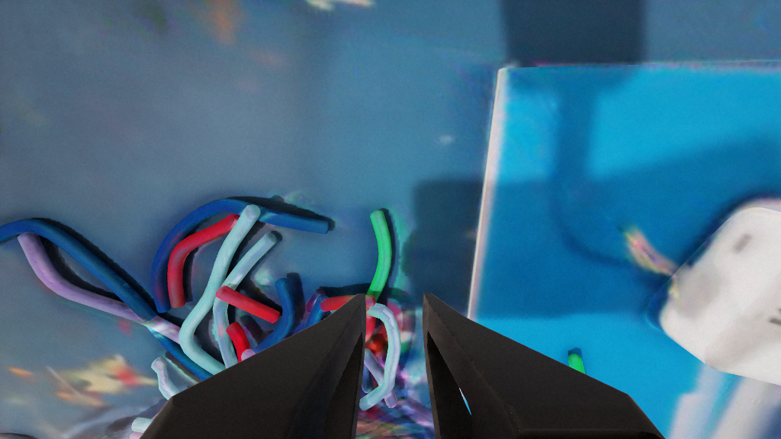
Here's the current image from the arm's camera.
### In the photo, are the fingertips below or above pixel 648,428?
Above.

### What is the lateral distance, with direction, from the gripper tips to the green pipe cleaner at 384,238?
Left by 0.4 centimetres.

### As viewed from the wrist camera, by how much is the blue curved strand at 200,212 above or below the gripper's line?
Up by 2.8 centimetres.

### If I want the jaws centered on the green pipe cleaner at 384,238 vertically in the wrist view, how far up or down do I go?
Up by 1.5 centimetres.

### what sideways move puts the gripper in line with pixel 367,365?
Left by 1.3 centimetres.

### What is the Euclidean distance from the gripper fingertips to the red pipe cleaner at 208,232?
9.1 centimetres.

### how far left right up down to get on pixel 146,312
Left by 12.3 centimetres, down by 2.5 centimetres.

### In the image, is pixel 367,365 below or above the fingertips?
Below.

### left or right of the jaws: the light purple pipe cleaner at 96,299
Left.

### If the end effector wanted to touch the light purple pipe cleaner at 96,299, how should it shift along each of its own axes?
Left by 14.5 centimetres, down by 1.7 centimetres, forward by 3.1 centimetres.

